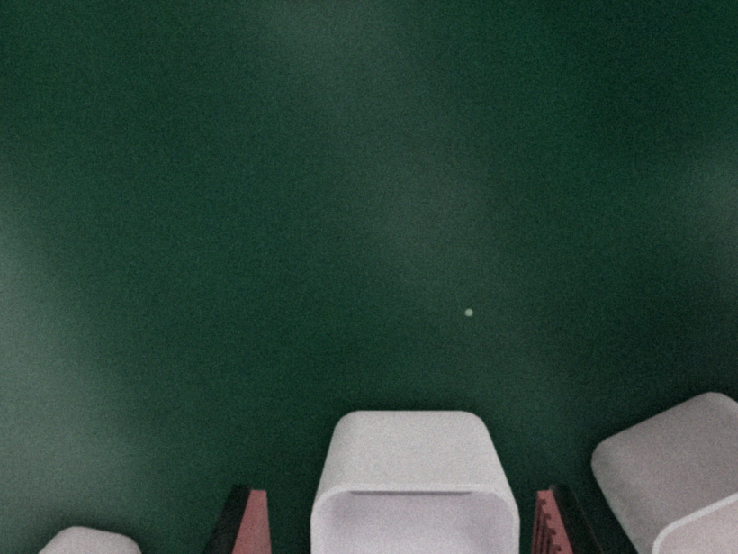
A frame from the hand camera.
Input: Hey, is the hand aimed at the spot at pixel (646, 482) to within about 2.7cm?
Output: No
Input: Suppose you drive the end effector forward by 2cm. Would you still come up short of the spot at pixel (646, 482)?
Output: No
